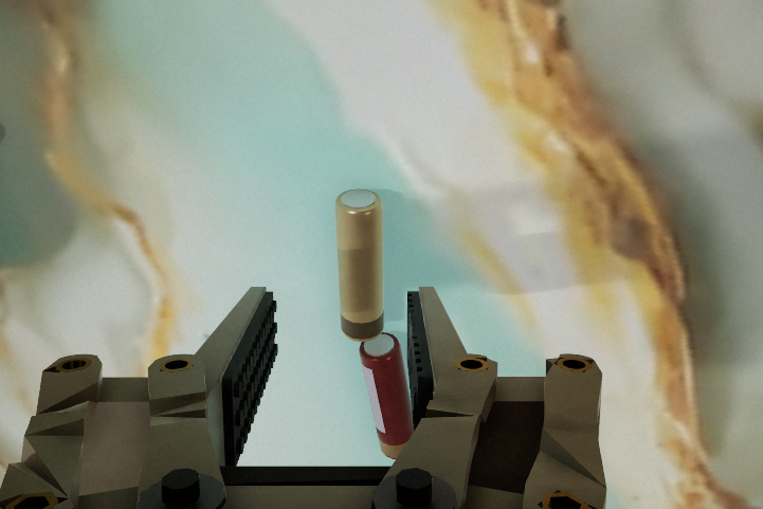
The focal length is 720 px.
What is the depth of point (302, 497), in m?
0.10
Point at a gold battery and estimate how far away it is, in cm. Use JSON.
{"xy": [364, 215], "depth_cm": 20.1}
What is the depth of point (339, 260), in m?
0.21
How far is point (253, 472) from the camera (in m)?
0.10
